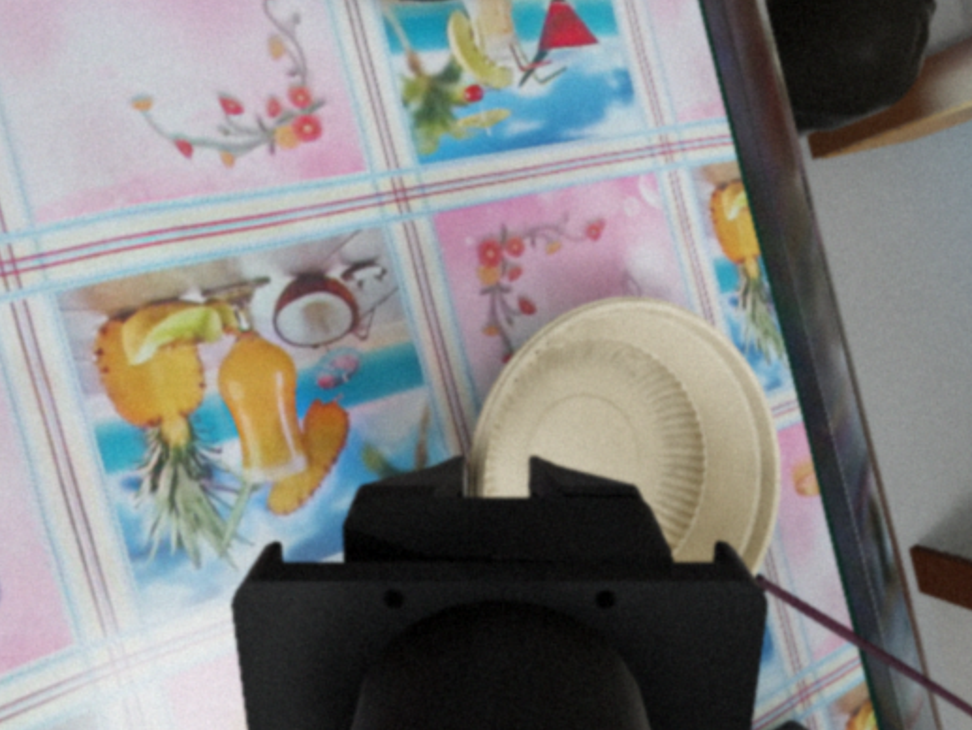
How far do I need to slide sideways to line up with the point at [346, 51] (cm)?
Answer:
Left by 6.5 centimeters.
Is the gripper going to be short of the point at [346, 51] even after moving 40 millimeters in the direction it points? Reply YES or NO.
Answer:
YES.
